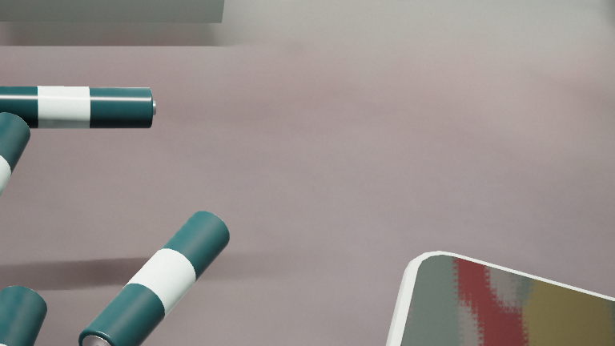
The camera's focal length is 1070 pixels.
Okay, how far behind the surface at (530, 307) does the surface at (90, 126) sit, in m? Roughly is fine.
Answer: 0.03 meters.
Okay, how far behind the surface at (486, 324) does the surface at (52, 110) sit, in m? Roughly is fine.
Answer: 0.03 meters.
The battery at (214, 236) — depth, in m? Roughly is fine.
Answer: 0.22 meters.
